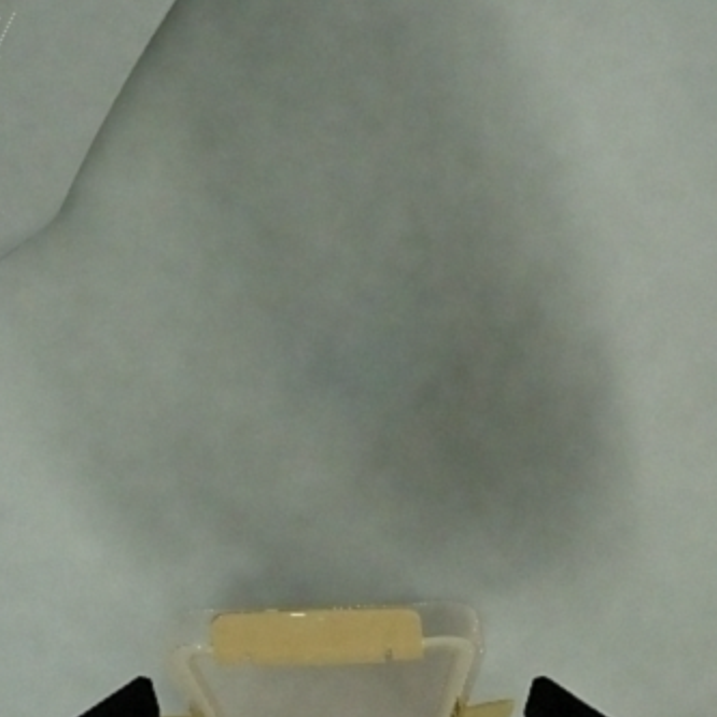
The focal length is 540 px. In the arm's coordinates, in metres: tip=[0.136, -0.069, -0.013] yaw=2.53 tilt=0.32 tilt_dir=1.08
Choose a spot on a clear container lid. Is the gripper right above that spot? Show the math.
Clear container lid: at (332, 711)
Where the gripper would land: (335, 554)
Error right in the picture ~ -0.003 m
Error up in the picture ~ -0.081 m
Picture right, in the arm's axes = (cos(yaw), sin(yaw)) = (cos(2.53), sin(2.53)) = (-0.819, 0.574)
Picture up, in the arm's axes = (-sin(yaw), cos(yaw)) = (-0.574, -0.819)
Move = error right * picture right + error up * picture up = -0.003 * (-0.819, 0.574) + (-0.081) * (-0.574, -0.819) = (0.049, 0.065) m
Target = tip + move = (0.136, -0.069) + (0.049, 0.065) = (0.185, -0.004) m
Distance to move = sqrt(0.049**2 + 0.065**2) = 0.081 m
Lined up (within 0.02 m)? 0.081 >= 0.02, so no
